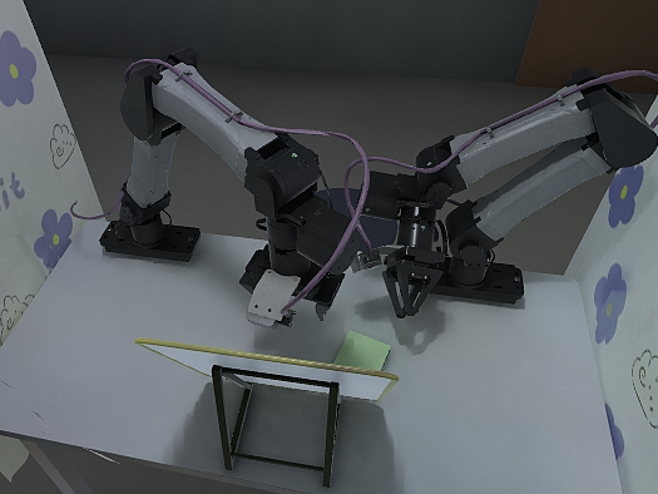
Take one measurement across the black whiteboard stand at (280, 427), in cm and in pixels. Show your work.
True size ≈ 15.8 cm
Endpoints: (218, 418), (335, 435)
Size in the image = √((335 - 218)² + (435 - 418)²) = 118 px
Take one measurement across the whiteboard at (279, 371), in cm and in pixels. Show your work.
True size ≈ 28.8 cm
Endpoints: (160, 355), (392, 387)
Size in the image = √((392 - 160)² + (387 - 355)²) = 234 px
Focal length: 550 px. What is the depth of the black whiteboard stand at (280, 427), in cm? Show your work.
Depth = focal length × true size / size in the image = 550 × 15.8 / 118 = 73.6 cm
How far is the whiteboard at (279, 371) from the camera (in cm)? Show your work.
Depth = focal length × true size / size in the image = 550 × 28.8 / 234 = 67.7 cm
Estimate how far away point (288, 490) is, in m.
0.802
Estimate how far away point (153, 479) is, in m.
1.576
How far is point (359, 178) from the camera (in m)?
2.485
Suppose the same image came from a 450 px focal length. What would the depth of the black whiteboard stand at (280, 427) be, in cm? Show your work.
Depth = focal length × true size / size in the image = 450 × 15.8 / 118 = 60.3 cm
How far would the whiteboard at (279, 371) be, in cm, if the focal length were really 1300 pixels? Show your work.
Depth = focal length × true size / size in the image = 1300 × 28.8 / 234 = 160.0 cm
